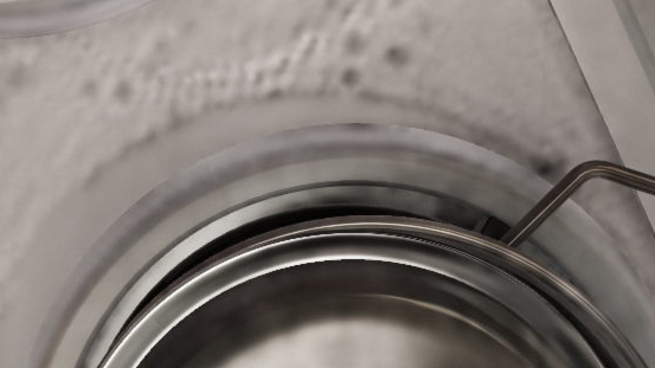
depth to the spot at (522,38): 0.21 m
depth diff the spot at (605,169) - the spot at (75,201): -0.05 m
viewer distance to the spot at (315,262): 0.16 m
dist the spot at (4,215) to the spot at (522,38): 0.11 m
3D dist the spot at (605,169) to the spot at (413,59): 0.06 m
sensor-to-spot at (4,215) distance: 0.22 m
